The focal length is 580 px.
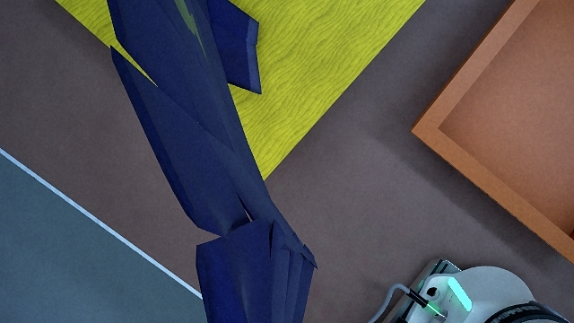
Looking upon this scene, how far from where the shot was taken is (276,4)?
631mm

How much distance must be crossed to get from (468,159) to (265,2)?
29.3 centimetres

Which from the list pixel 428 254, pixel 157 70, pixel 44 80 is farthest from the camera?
pixel 428 254

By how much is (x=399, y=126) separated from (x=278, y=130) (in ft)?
0.58

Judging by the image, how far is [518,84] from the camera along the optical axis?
0.73 metres

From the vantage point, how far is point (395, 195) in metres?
0.74

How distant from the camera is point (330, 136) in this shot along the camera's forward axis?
0.73 metres

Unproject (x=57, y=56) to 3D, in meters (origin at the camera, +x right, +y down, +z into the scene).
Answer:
(-0.277, -0.126, 0.698)

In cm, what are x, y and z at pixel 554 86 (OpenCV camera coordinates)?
(34.2, -9.6, 73.8)

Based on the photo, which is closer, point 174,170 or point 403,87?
point 174,170

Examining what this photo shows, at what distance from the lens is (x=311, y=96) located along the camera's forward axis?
25.35 inches

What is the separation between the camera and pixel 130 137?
0.71 m

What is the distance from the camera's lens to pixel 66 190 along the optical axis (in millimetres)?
715

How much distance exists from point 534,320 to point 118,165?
1.657 feet

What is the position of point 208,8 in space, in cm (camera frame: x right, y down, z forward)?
(-8.0, -15.5, 58.7)

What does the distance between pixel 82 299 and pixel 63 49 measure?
932 millimetres

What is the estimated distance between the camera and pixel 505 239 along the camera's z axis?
2.494 ft

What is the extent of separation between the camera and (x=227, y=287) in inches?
6.65

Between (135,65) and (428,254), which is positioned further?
(428,254)

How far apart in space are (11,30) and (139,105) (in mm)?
583

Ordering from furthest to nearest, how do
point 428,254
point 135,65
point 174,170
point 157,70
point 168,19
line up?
1. point 428,254
2. point 135,65
3. point 168,19
4. point 157,70
5. point 174,170

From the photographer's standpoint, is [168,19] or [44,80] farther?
[44,80]

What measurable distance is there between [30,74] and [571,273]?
73.9cm
